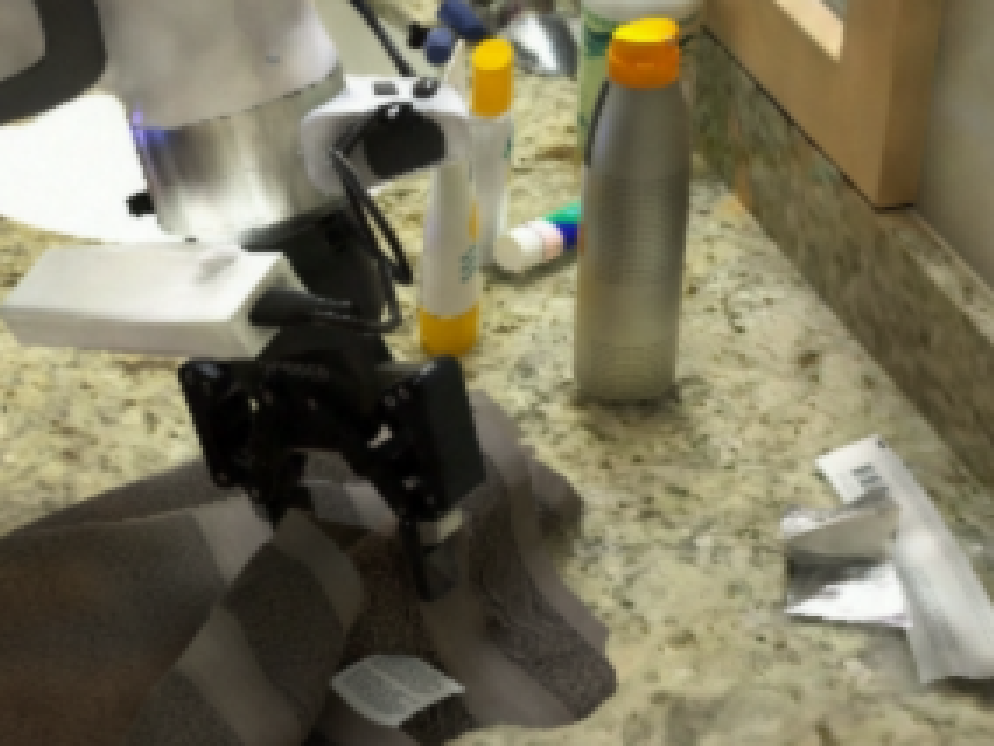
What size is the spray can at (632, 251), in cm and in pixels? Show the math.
True size ≈ 19.5 cm
Edge pixels: (624, 402), (645, 18)
Size in the image = √((645 - 624)² + (402 - 18)²) = 385 px
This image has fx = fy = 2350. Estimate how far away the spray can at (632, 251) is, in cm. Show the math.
Distance = focal length · true size / size in the image = 2350 · 19.5 / 385 = 119.0 cm
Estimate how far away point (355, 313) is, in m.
0.82
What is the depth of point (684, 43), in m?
1.32
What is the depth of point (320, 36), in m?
0.91
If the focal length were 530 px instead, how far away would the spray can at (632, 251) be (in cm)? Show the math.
Distance = focal length · true size / size in the image = 530 · 19.5 / 385 = 26.8 cm
